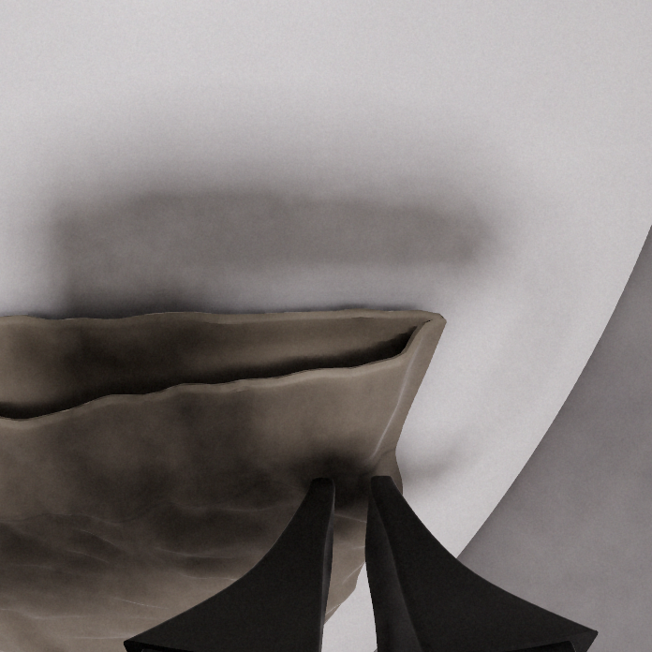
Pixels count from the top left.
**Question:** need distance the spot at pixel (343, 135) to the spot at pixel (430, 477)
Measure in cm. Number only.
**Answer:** 12.1

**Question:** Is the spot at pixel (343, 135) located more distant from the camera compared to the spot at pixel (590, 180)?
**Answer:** No.

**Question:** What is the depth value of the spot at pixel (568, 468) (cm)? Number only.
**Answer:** 15.8

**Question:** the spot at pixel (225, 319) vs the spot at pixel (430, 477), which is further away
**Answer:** spot at pixel (430, 477)

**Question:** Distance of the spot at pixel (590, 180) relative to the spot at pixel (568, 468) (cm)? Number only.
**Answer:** 11.9

